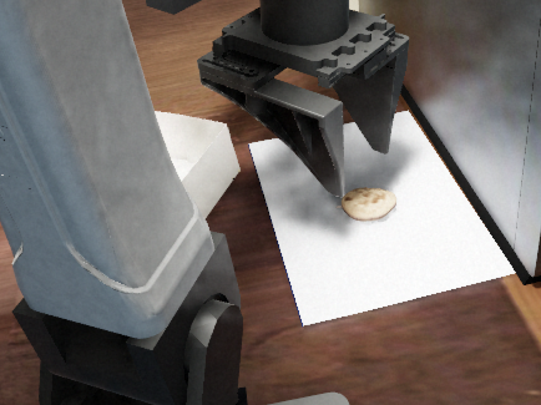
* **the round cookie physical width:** 41 mm
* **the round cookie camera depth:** 528 mm
